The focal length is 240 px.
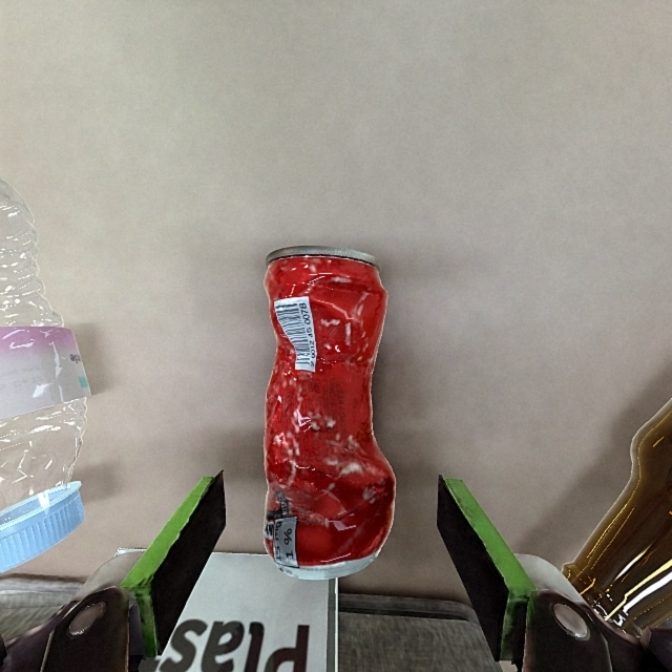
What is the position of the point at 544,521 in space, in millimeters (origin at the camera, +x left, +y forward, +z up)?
(-118, 135, -105)

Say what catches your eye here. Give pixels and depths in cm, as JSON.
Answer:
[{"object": "red crushed can", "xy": [335, 475], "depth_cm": 8.7}]

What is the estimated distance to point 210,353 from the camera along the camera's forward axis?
0.435ft

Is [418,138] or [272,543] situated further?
[418,138]

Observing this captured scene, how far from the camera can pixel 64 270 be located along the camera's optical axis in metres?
0.132

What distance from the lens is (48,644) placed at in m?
0.046

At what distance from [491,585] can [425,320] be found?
4.04 inches

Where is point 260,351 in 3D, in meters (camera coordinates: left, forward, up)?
(0.042, 0.133, -0.008)

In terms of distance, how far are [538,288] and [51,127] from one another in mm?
282

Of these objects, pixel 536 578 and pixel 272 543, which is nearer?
pixel 536 578

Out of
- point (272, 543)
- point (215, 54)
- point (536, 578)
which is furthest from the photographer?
point (215, 54)

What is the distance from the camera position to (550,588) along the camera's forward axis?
0.196 feet

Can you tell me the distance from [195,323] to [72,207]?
3.65 inches

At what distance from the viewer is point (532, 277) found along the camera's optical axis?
0.436 feet

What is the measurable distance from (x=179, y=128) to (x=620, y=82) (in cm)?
24.5

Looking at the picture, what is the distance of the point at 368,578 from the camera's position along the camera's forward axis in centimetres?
13.4

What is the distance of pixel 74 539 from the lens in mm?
133

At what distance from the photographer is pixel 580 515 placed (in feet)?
0.442
